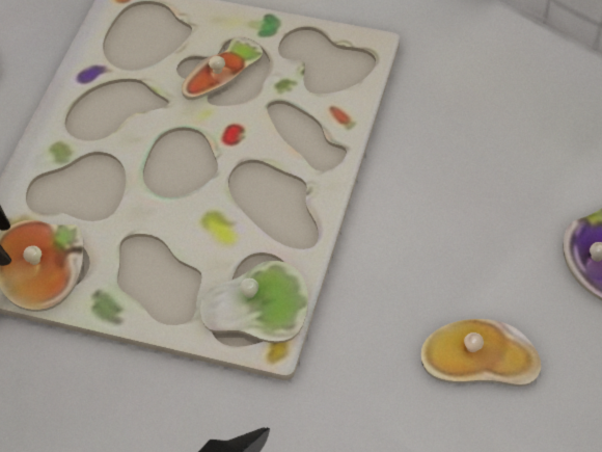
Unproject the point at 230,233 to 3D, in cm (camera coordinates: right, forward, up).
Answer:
(-4.6, 72.1, -0.5)

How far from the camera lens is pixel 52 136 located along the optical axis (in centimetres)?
77.0

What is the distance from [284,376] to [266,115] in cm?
20.6

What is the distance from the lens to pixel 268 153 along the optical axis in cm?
75.9

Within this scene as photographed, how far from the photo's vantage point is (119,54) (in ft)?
2.69

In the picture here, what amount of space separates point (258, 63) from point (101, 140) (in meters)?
0.13

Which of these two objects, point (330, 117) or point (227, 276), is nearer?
point (227, 276)

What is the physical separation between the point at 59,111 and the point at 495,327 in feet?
1.13

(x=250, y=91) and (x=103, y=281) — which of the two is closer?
(x=103, y=281)

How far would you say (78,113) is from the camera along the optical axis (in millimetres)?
786

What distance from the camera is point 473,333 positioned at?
67.0cm

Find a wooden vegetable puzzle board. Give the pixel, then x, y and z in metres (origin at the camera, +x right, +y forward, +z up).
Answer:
(131, 149), at (-0.119, 0.763, 0.054)

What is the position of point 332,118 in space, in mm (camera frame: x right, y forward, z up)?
(22, 777, 75)

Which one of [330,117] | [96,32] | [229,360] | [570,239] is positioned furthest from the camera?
[96,32]

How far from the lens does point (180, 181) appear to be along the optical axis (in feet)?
2.46

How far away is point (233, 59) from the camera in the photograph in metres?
0.81

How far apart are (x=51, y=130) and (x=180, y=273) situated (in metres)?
0.15

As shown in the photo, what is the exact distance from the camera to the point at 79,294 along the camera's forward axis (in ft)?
2.28
